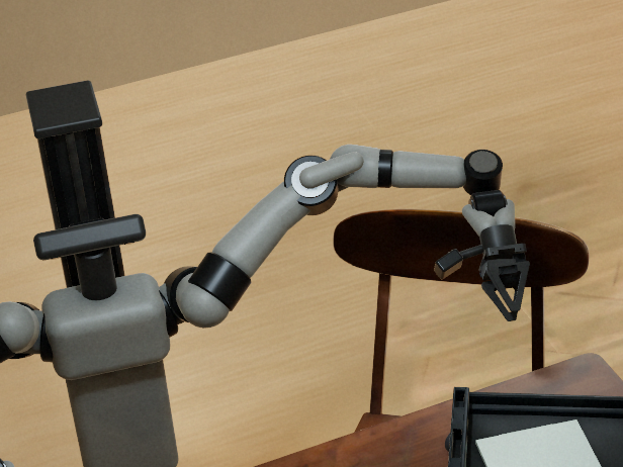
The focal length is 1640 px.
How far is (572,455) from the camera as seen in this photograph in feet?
8.22

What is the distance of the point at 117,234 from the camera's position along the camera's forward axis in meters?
2.65

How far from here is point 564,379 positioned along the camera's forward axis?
278.1cm

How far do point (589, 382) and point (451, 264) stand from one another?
35.0cm

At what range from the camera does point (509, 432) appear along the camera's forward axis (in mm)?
2565

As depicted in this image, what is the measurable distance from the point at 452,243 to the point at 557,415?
501 millimetres

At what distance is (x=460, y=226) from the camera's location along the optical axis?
2.98 metres

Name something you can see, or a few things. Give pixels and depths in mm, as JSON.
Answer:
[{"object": "black base tray", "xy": [482, 421], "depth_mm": 2592}]

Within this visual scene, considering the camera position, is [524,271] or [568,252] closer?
[524,271]

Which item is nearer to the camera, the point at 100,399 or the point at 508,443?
the point at 508,443

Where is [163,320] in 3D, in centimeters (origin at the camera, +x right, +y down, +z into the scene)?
(-24.7, 14.6, 273.4)

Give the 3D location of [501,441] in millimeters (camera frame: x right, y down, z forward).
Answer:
(293, 321, 2541)

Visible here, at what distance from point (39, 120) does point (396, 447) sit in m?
0.78

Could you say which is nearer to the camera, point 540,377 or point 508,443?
point 508,443

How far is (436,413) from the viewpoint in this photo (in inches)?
107.62

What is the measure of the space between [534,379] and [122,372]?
0.70m

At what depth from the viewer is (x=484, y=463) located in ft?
8.24

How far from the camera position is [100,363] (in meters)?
2.74
